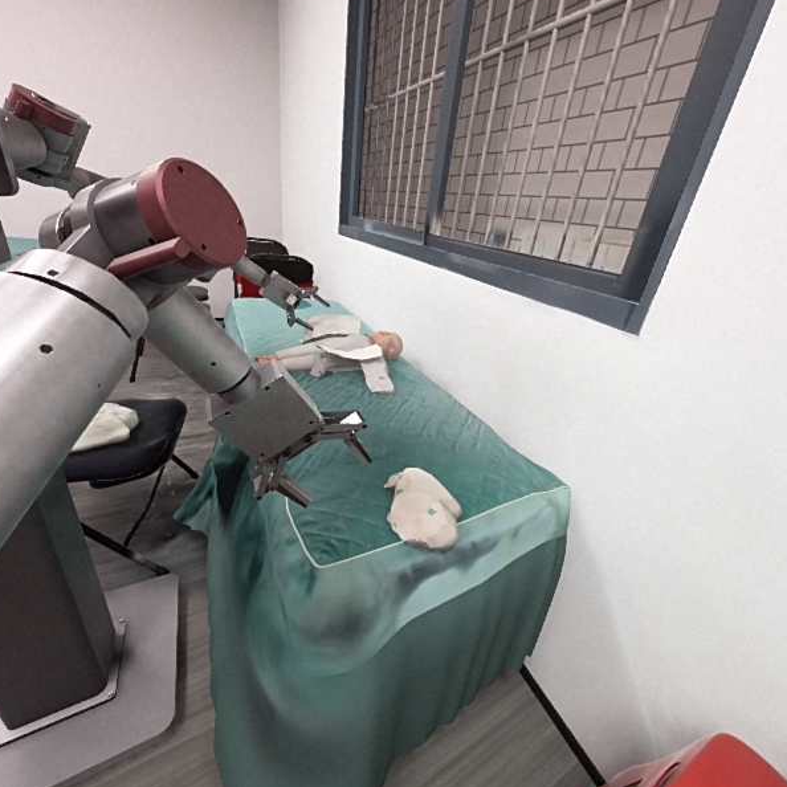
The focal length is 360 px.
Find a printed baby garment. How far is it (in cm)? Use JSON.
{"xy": [414, 522], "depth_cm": 60.8}
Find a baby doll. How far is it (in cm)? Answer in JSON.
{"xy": [354, 353], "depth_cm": 117.8}
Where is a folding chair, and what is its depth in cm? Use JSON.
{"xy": [153, 415], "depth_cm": 121.5}
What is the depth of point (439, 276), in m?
1.210
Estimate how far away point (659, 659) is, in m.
0.691
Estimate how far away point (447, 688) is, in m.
0.731
